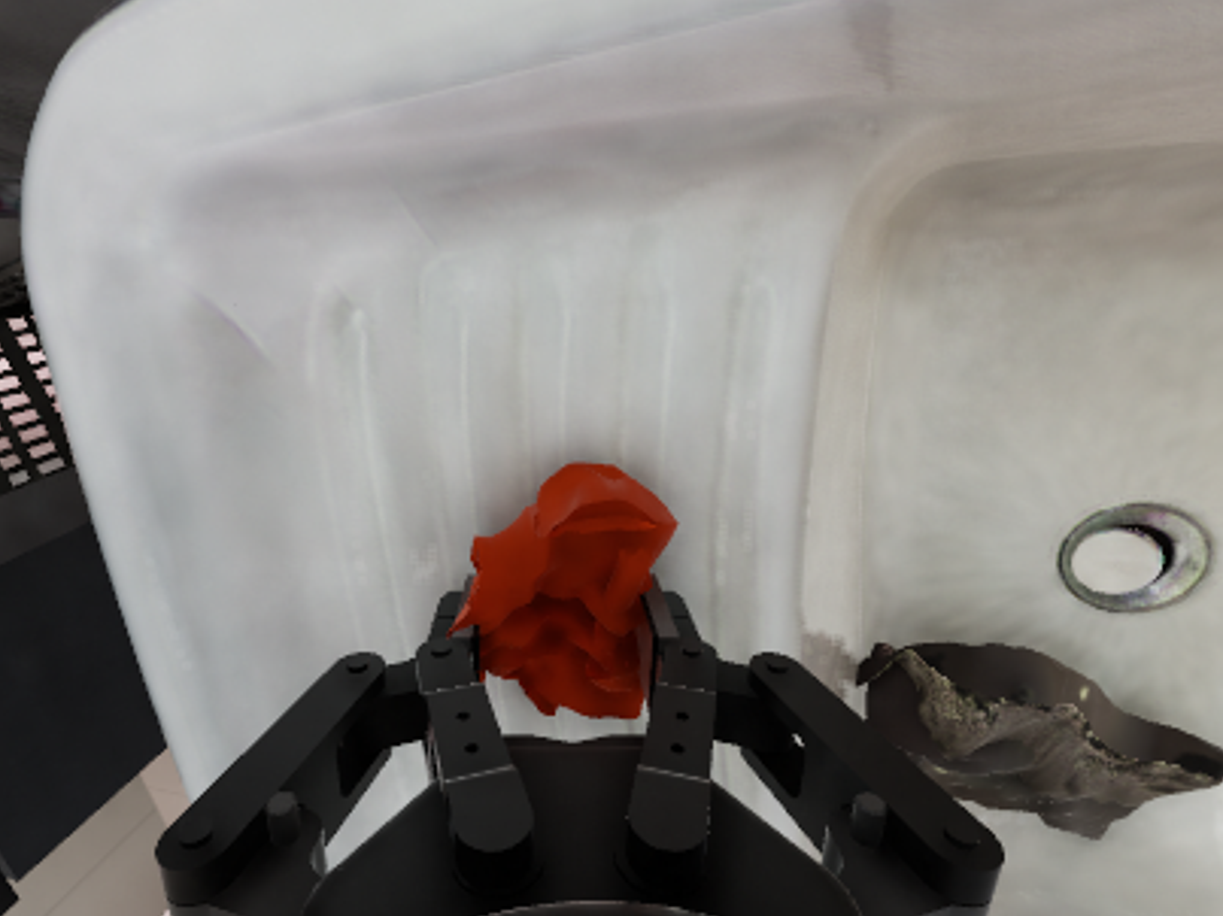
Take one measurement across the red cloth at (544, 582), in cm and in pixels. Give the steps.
Real size: about 4.4 cm
Opposite edges: (476, 569), (639, 601)
Size in the image = sqrt((639 - 476)^2 + (601 - 569)^2) = 166 px
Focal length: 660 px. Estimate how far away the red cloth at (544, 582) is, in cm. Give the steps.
Depth = focal length * real size / size in the image = 660 * 4.4 / 166 = 17.5 cm
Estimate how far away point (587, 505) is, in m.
0.169
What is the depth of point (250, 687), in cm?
19.8
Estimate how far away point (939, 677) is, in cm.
33.5
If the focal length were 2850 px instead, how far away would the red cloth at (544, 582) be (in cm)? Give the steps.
Depth = focal length * real size / size in the image = 2850 * 4.4 / 166 = 75.5 cm
